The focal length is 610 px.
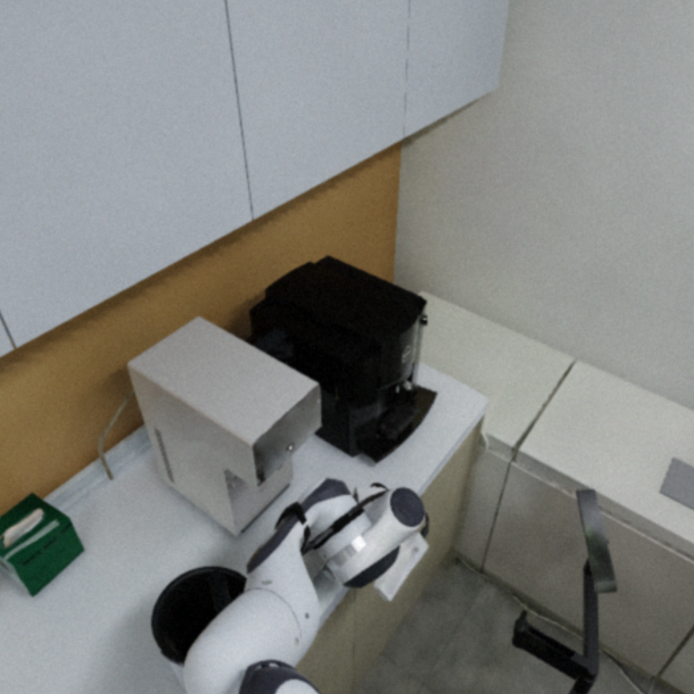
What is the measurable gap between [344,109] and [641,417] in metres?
1.266

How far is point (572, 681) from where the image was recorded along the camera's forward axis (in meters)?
1.927

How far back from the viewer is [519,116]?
1613mm

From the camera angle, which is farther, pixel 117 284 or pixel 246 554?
pixel 246 554

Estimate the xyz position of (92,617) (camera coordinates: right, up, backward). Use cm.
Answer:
(-47.2, -50.4, -124.4)

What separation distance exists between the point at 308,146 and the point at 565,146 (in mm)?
850

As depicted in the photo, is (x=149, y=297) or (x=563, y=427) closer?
(x=149, y=297)

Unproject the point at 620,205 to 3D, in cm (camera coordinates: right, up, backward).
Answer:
(74.1, 38.4, -156.9)

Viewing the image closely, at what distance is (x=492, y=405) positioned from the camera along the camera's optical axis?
179.6 centimetres

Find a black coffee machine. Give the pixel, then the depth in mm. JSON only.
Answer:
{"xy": [345, 365], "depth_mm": 1307}

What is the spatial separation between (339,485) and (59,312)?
0.497 m

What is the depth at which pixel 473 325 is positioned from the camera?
6.773 ft

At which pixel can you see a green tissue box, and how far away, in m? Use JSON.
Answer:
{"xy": [40, 561], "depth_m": 1.252}

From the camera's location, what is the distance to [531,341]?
200.2 centimetres

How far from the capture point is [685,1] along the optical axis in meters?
1.226

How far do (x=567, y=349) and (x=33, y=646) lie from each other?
1571 millimetres

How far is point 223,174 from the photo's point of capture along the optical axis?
0.950 metres

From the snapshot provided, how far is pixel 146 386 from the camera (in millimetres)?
1203

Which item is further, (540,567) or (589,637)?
(540,567)
